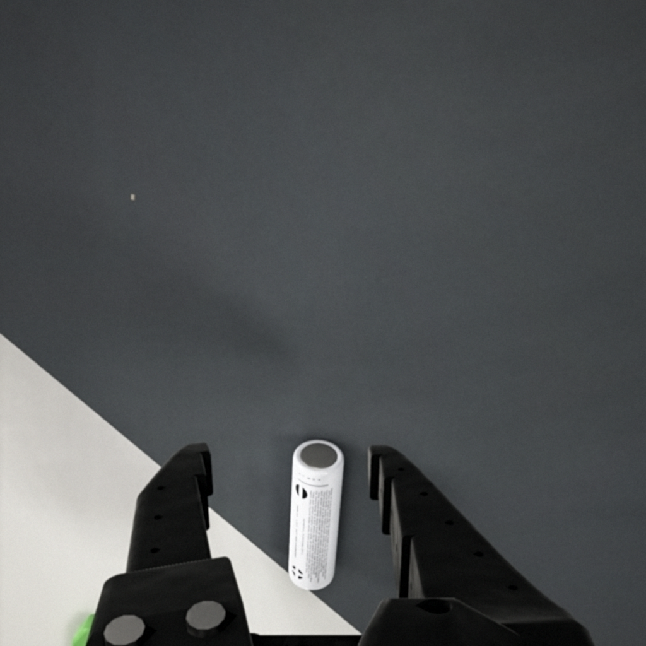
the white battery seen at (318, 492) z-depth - 214 millimeters
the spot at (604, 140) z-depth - 165 millimeters
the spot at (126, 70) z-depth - 176 millimeters
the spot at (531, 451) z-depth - 212 millimeters
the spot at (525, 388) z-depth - 201 millimeters
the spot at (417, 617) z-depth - 97 millimeters
